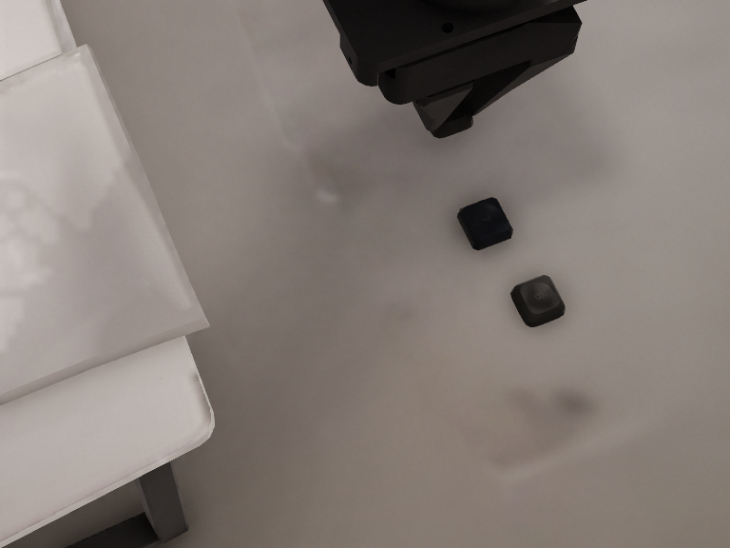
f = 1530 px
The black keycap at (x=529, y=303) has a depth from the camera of 59.4 centimetres.
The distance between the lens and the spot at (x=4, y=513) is 41.3 centimetres.
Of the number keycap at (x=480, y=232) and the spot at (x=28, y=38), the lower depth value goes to the spot at (x=28, y=38).
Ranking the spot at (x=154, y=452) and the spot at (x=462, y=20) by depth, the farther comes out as the spot at (x=462, y=20).
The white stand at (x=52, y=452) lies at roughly 41.7 centimetres from the camera.
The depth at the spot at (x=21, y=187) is 44.4 centimetres.
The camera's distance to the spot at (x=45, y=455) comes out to 41.8 centimetres.
